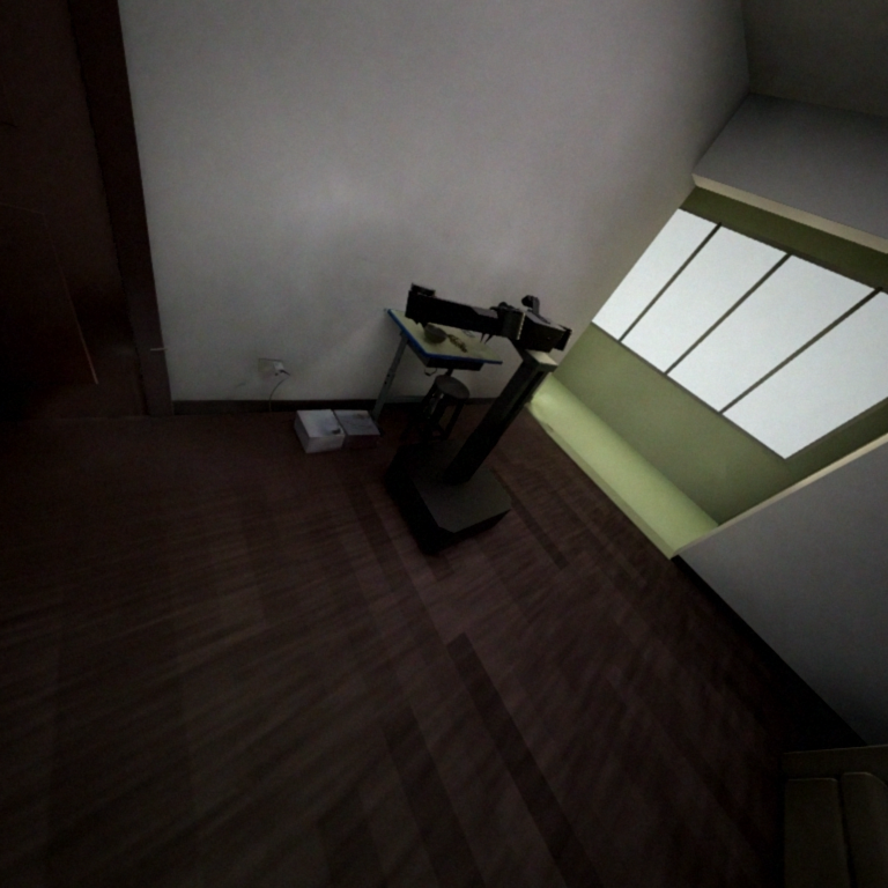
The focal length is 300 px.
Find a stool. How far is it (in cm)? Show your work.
Position in the image: (453, 389)
Endpoints: (420, 404), (454, 424)
Size in the image = √((454 − 420)² + (424 − 404)²) = 39 px
Physical size ≈ 26.2 cm
Distance = focal length × physical size ÷ size in the image = 300 × 26.2 ÷ 39 = 201.5 cm
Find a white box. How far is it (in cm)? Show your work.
Position in the image: (317, 430)
Endpoints: (296, 432), (342, 430)
Size in the image = √((342 − 296)² + (432 − 430)²) = 46 px
Physical size ≈ 27.2 cm
Distance = focal length × physical size ÷ size in the image = 300 × 27.2 ÷ 46 = 177.4 cm
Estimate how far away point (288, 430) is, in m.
1.84
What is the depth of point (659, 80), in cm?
165.7
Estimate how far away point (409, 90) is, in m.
1.16
